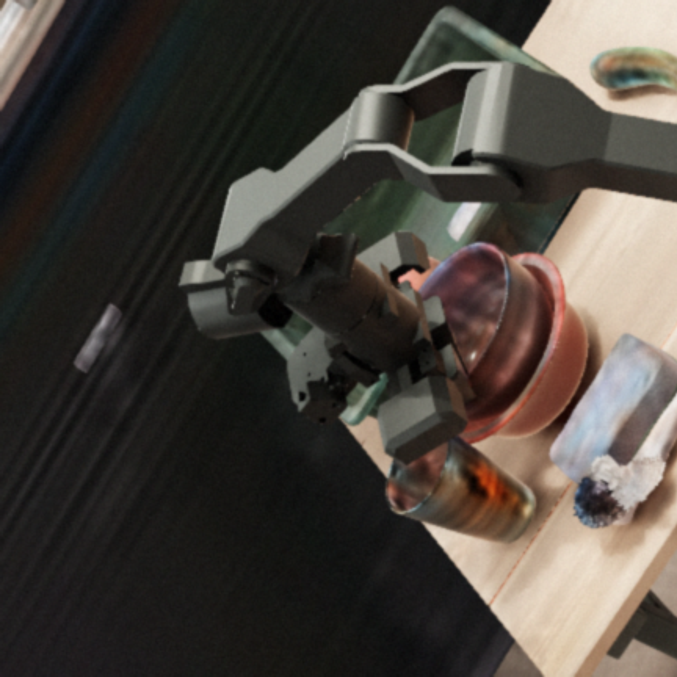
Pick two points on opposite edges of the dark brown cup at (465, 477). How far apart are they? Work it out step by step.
Actual span ≈ 6.5 cm
Edges: (448, 529), (476, 448)
Span in pixels = √((476 - 448)² + (529 - 448)²) = 86 px
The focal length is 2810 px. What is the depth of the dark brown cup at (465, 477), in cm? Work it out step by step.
Depth = focal length × actual span / span in pixels = 2810 × 6.5 / 86 = 212.4 cm
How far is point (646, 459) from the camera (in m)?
2.029
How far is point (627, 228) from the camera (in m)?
2.227
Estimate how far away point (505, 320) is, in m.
2.108
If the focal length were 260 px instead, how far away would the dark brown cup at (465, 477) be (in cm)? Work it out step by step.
Depth = focal length × actual span / span in pixels = 260 × 6.5 / 86 = 19.7 cm
